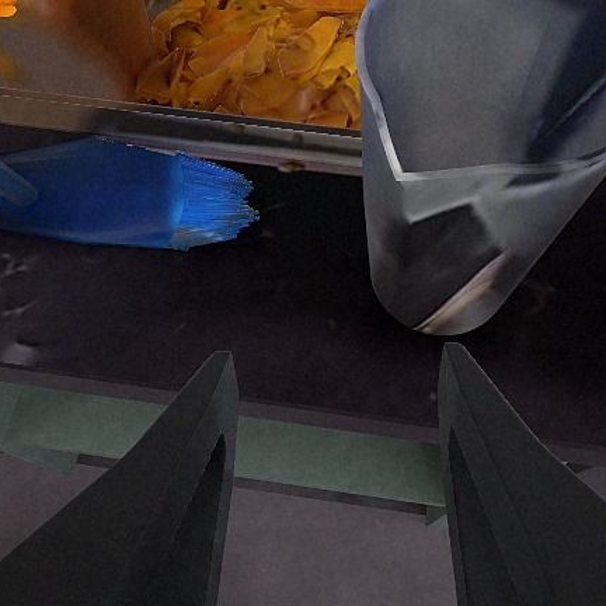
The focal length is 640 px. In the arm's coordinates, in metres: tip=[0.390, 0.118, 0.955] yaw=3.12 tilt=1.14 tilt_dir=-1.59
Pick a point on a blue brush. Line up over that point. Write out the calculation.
Blue brush: pixel (96, 212)
Going straight down, the gripper lands at: (344, 557)
Gap right in the image ≈ -0.131 m
Gap up in the image ≈ 0.142 m
Image right, in the arm's axes = (cos(yaw), sin(yaw)) = (cos(3.12), sin(3.12)) = (-1.000, 0.022)
Image up, in the arm's axes = (-sin(yaw), cos(yaw)) = (-0.022, -1.000)
Move = gap right × image right + gap up × image up = -0.131 × (-1.000, 0.022) + 0.142 × (-0.022, -1.000) = (0.128, -0.145) m
Target = tip + move = (0.390, 0.118) + (0.128, -0.145) = (0.518, -0.027) m
Length of the move = √(0.128² + (-0.145)²) = 0.193 m
Lined up before moving (within 0.02 m)? 0.193 ≥ 0.02, so no
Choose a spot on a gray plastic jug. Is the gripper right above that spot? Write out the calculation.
Gray plastic jug: pixel (476, 100)
Going straight down, the gripper lands at: (344, 557)
Gap right in the image ≈ 0.056 m
Gap up in the image ≈ 0.150 m
Image right, in the arm's axes = (cos(yaw), sin(yaw)) = (cos(3.12), sin(3.12)) = (-1.000, 0.022)
Image up, in the arm's axes = (-sin(yaw), cos(yaw)) = (-0.022, -1.000)
Move = gap right × image right + gap up × image up = 0.056 × (-1.000, 0.022) + 0.150 × (-0.022, -1.000) = (-0.059, -0.149) m
Target = tip + move = (0.390, 0.118) + (-0.059, -0.149) = (0.331, -0.031) m
Length of the move = √((-0.059)² + (-0.149)²) = 0.160 m
Lined up (within 0.02 m)? 0.160 ≥ 0.02, so no
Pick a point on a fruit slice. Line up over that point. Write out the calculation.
Fruit slice: pixel (299, 61)
Going straight down, the gripper lands at: (344, 557)
Gap right in the image ≈ -0.032 m
Gap up in the image ≈ 0.300 m
Image right, in the arm's axes = (cos(yaw), sin(yaw)) = (cos(3.12), sin(3.12)) = (-1.000, 0.022)
Image up, in the arm's axes = (-sin(yaw), cos(yaw)) = (-0.022, -1.000)
Move = gap right × image right + gap up × image up = -0.032 × (-1.000, 0.022) + 0.300 × (-0.022, -1.000) = (0.025, -0.301) m
Target = tip + move = (0.390, 0.118) + (0.025, -0.301) = (0.415, -0.183) m
Length of the move = √(0.025² + (-0.301)²) = 0.302 m
Lined up before moving (within 0.02 m)? 0.302 ≥ 0.02, so no
